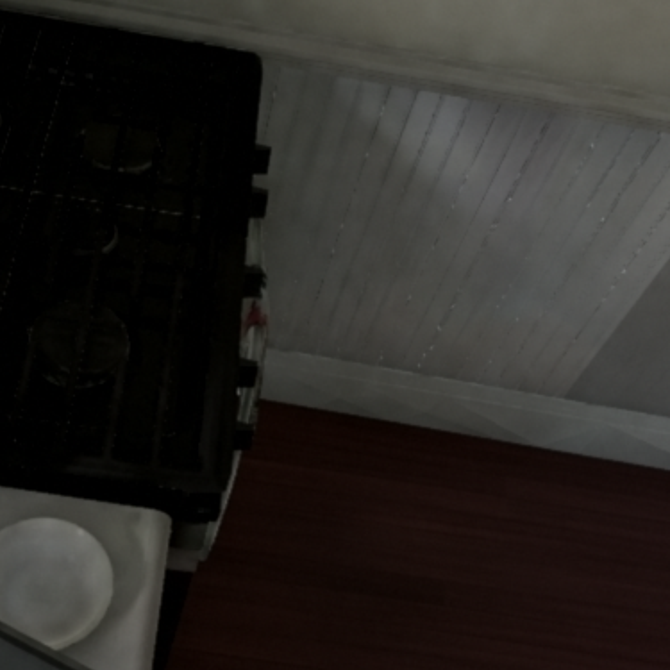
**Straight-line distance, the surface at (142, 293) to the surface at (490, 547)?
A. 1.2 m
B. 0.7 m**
A.

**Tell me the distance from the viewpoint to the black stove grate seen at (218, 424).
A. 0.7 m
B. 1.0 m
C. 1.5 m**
B.

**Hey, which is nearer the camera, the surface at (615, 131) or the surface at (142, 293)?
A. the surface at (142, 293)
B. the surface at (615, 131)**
A.

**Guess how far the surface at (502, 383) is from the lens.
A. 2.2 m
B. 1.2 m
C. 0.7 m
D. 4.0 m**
A.

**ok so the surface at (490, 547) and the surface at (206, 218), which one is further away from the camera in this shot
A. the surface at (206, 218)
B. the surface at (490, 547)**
B.

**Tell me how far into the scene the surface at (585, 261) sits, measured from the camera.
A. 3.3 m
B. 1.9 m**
B.

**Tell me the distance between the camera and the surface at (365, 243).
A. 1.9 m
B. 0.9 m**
A.

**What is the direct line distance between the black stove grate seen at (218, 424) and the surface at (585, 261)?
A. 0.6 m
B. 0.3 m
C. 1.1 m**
C.

